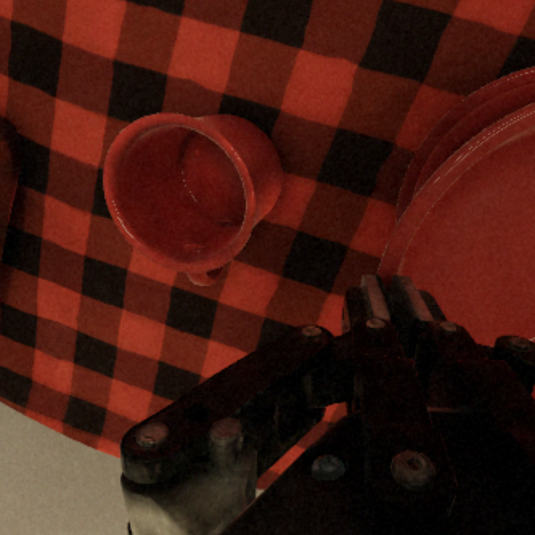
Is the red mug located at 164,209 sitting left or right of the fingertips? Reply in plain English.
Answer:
The lateral correction needed for the red mug located at 164,209 is to the left.
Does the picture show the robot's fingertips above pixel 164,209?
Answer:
No.
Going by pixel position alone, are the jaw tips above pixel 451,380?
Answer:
Yes.
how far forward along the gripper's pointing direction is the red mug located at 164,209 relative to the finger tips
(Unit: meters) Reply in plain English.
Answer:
The red mug located at 164,209 lies ahead of the gripper tips, along the gripper axis, by 0.148m.
